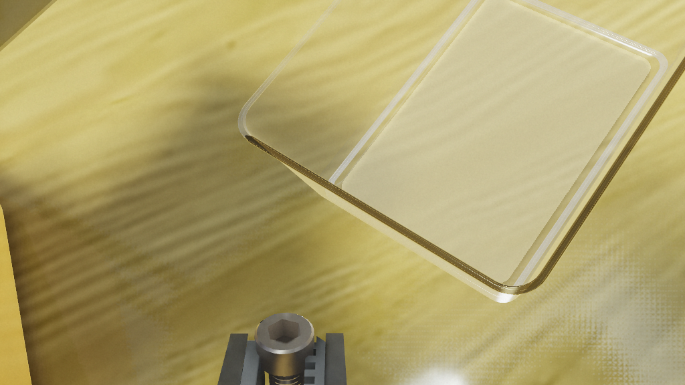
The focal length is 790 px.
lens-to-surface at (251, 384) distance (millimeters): 148
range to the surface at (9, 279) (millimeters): 279
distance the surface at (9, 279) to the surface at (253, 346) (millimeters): 156
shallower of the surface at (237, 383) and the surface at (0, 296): surface at (237, 383)
